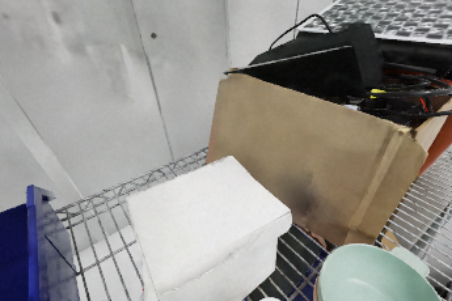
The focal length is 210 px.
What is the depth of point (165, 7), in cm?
86.1
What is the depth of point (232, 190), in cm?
25.6
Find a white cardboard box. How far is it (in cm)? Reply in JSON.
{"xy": [237, 220], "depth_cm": 22.1}
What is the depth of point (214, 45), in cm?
108.0
